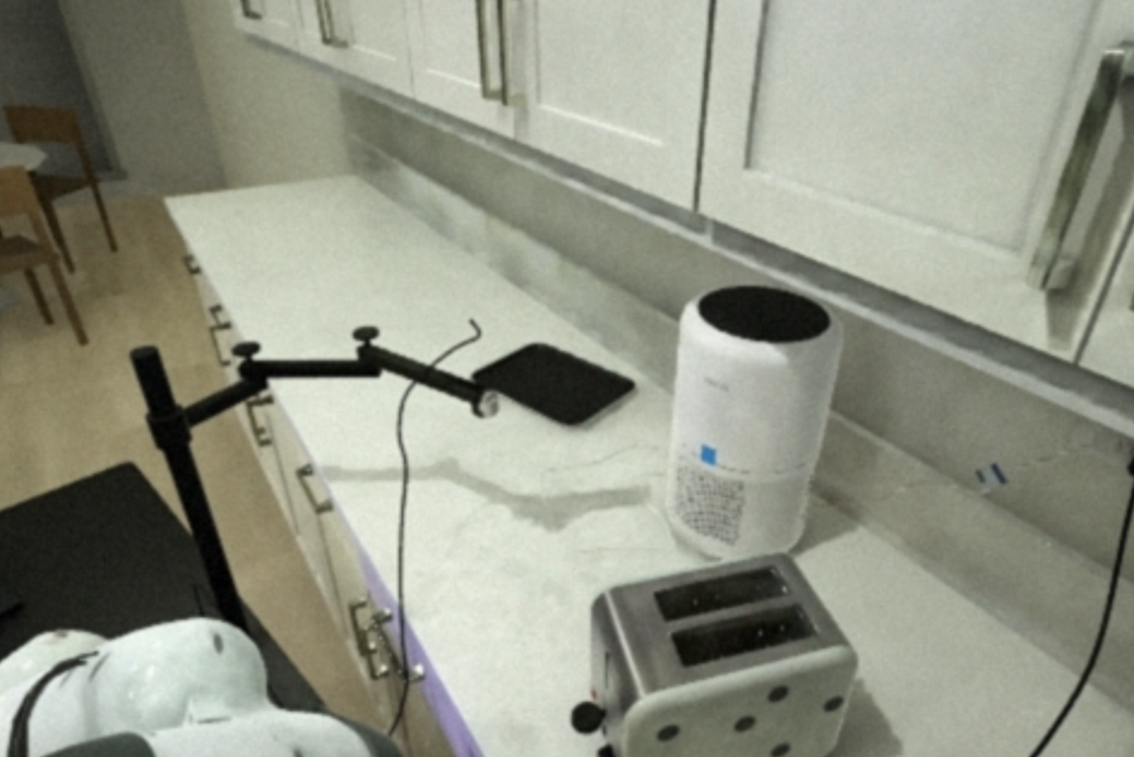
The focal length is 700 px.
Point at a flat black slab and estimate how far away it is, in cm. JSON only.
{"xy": [553, 385], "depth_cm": 143.5}
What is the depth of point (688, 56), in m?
0.692
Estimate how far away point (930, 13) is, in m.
0.500
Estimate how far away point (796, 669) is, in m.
0.660
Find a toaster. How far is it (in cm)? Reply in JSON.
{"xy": [743, 628], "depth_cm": 72.1}
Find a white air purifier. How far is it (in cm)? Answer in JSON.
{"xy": [743, 376], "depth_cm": 86.7}
